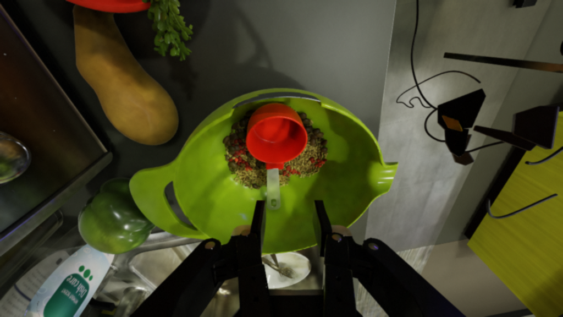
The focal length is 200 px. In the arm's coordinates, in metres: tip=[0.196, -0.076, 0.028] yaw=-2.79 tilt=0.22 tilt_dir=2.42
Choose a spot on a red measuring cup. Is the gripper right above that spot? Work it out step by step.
Red measuring cup: at (270, 137)
Going straight down, the gripper lands at: (279, 156)
Offset right in the picture ≈ -0.009 m
Offset up in the picture ≈ 0.014 m
Picture right, in the arm's axes = (cos(yaw), sin(yaw)) = (cos(-2.79), sin(-2.79)) = (-0.939, -0.344)
Picture up, in the arm's axes = (-sin(yaw), cos(yaw)) = (0.344, -0.939)
Move = offset right · picture right + offset up · picture up = -0.009 · (-0.939, -0.344) + 0.014 · (0.344, -0.939) = (0.013, -0.010) m
Target = tip + move = (0.196, -0.076) + (0.013, -0.010) = (0.209, -0.086) m
Length of the move = √(0.013² + (-0.010)²) = 0.016 m
Lined up (within 0.02 m)? 0.016 < 0.02, so yes
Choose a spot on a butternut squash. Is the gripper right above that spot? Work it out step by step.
Butternut squash: at (131, 86)
Going straight down, the gripper lands at: (279, 156)
Offset right in the picture ≈ -0.122 m
Offset up in the picture ≈ 0.081 m
Picture right, in the arm's axes = (cos(yaw), sin(yaw)) = (cos(-2.79), sin(-2.79)) = (-0.939, -0.344)
Picture up, in the arm's axes = (-sin(yaw), cos(yaw)) = (0.344, -0.939)
Move = offset right · picture right + offset up · picture up = -0.122 · (-0.939, -0.344) + 0.081 · (0.344, -0.939) = (0.142, -0.034) m
Target = tip + move = (0.196, -0.076) + (0.142, -0.034) = (0.338, -0.110) m
Length of the move = √(0.142² + (-0.034)²) = 0.146 m
Lined up (within 0.02 m)? 0.146 ≥ 0.02, so no
